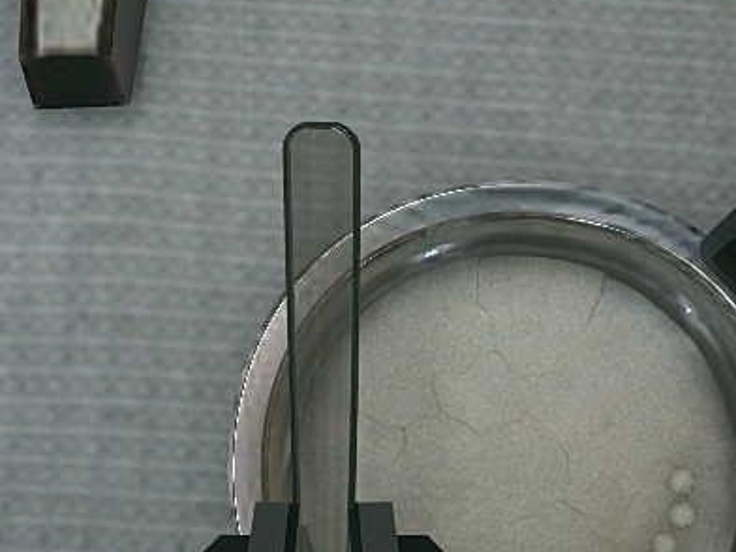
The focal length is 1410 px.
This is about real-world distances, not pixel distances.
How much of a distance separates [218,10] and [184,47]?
0.55 inches

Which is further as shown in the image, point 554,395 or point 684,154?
point 684,154

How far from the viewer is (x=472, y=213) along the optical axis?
1.098 ft

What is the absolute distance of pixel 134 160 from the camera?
0.38m

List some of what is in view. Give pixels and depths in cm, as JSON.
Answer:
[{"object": "transparent grey spoon", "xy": [312, 408], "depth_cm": 20.3}, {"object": "long dark red box", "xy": [77, 40], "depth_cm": 35.0}]

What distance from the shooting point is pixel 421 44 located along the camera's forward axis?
382 millimetres

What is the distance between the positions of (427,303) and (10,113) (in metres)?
0.12

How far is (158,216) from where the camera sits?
1.222 feet

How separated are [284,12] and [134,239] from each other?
74mm

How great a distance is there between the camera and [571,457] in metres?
0.34

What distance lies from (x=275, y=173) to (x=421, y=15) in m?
0.06

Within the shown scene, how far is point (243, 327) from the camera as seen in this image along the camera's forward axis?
1.205 feet

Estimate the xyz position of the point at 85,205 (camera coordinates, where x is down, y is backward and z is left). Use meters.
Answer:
(-0.019, -0.373, 0.075)

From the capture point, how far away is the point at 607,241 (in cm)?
34.1

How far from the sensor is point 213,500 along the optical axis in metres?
0.36

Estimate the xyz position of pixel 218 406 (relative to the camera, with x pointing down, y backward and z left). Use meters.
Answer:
(0.034, -0.364, 0.039)

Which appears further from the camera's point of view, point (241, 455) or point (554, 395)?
point (554, 395)

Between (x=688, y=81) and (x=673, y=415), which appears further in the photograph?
(x=688, y=81)
